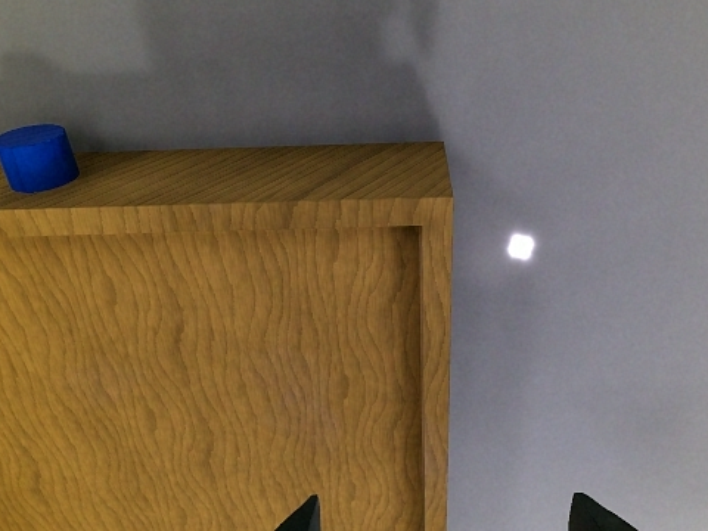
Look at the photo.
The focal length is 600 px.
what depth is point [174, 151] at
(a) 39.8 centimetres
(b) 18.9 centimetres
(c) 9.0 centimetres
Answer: (b) 18.9 centimetres
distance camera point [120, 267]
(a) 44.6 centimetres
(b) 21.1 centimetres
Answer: (b) 21.1 centimetres
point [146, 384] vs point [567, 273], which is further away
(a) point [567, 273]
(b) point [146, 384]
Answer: (b) point [146, 384]
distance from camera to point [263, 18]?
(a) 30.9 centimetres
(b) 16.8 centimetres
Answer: (b) 16.8 centimetres
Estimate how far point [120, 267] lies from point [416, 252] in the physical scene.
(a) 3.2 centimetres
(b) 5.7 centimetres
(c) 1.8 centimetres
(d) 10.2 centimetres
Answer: (d) 10.2 centimetres
